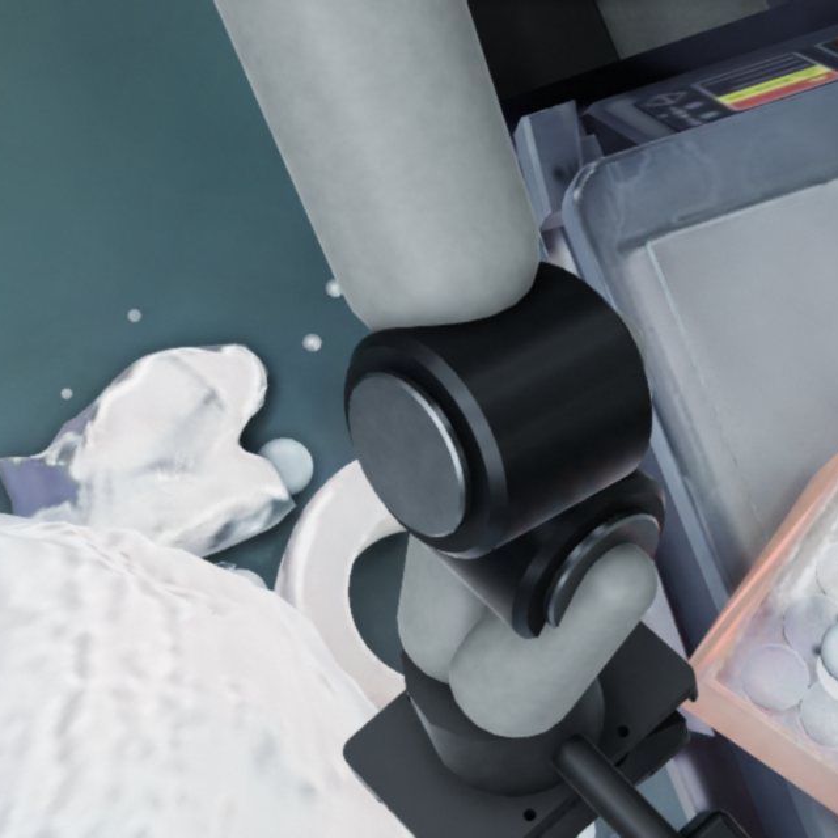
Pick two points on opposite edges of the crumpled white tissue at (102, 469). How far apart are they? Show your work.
True size ~ 10.3 cm
Edges: (6, 489), (239, 442)
Size in the image = sqrt((239 - 6)**2 + (489 - 442)**2) = 238 px
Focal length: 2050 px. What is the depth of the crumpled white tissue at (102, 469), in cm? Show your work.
Distance = focal length * true size / size in the image = 2050 * 10.3 / 238 = 88.7 cm
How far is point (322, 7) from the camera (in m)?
0.496
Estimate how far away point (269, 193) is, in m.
0.931
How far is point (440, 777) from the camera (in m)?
0.660
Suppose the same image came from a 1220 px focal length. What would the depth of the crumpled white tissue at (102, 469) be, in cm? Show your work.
Distance = focal length * true size / size in the image = 1220 * 10.3 / 238 = 52.8 cm
